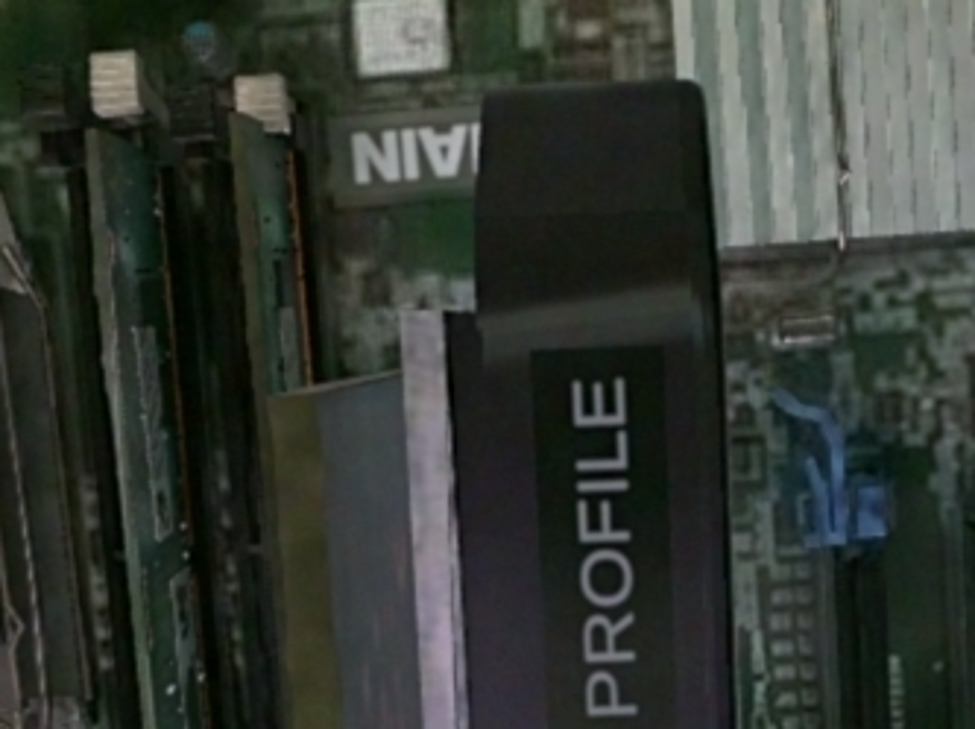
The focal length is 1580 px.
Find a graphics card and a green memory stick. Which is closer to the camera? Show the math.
Graphics card: pixel (431, 540), depth ≈ 5.7 cm
Green memory stick: pixel (150, 572), depth ≈ 21.6 cm
Depths: 5.7 < 21.6
Closer: graphics card
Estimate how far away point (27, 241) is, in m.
0.24
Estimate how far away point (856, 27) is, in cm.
22.2
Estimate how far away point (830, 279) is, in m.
0.24
